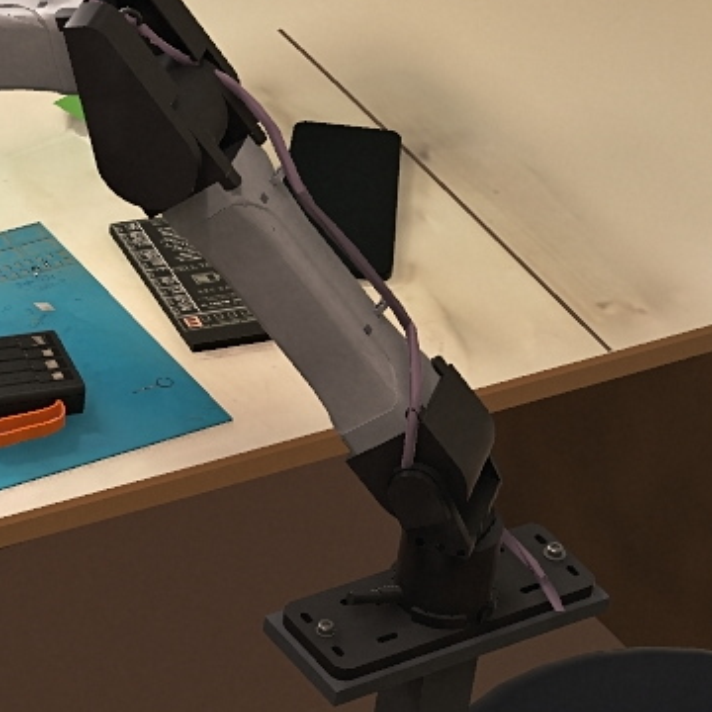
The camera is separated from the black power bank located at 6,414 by 2.80 meters.
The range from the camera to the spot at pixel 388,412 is 2.60 meters.
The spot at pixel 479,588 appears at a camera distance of 2.67 meters.
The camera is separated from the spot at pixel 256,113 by 2.58 meters.
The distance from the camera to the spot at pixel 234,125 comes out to 2.58 meters.
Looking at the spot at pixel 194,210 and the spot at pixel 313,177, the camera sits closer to the spot at pixel 194,210.
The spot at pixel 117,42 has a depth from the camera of 2.50 meters.
